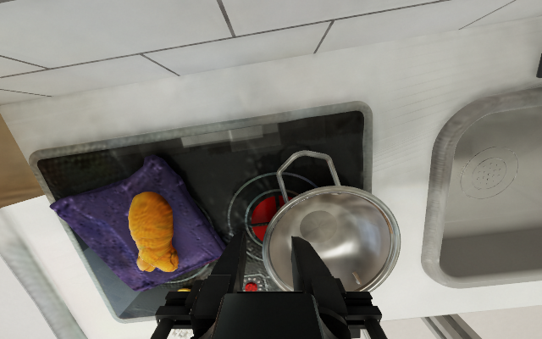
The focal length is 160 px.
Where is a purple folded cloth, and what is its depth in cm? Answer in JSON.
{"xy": [100, 230], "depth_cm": 13.3}
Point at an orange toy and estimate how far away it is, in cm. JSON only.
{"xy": [145, 215], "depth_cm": 11.5}
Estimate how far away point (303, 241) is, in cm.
10.6
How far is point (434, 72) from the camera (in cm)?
11.4
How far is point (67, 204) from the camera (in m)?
0.127
